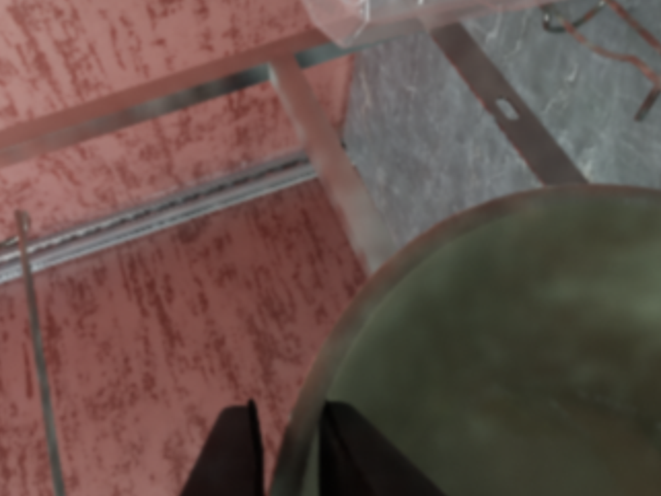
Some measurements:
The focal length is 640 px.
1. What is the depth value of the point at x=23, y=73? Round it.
About 48 centimeters
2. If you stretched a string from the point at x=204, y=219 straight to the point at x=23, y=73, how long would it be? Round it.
About 36 centimeters
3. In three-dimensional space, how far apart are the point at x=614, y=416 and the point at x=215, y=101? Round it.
About 56 centimeters
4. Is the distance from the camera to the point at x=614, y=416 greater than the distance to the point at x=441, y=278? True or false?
True
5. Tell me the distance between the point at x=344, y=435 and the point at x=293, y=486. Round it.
About 1 centimeter
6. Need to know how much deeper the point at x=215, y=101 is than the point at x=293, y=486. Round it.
About 56 centimeters
